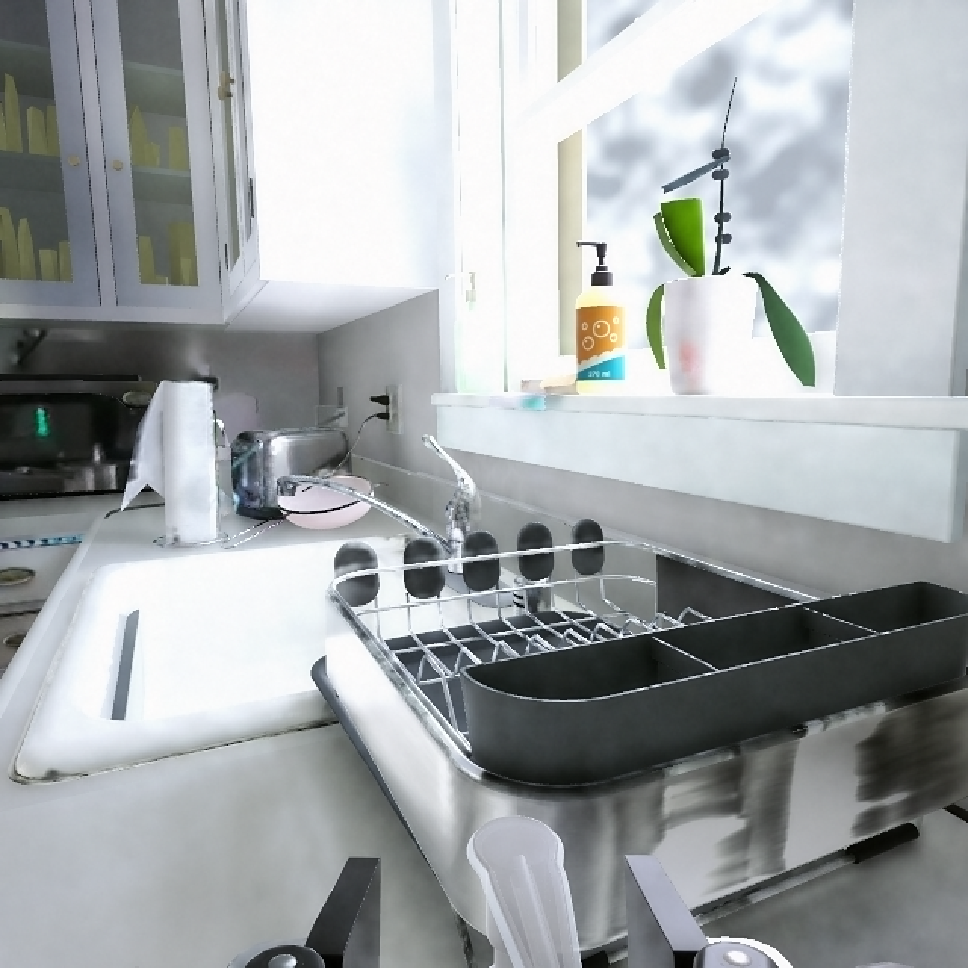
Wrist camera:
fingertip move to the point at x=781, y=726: 0.128 m to the right, 0.001 m up, 0.162 m forward
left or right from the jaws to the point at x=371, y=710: left
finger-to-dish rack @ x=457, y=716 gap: 0.395 m
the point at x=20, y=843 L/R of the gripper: left
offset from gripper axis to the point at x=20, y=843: 0.285 m to the left, 0.093 m down
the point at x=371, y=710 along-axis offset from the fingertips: 0.262 m
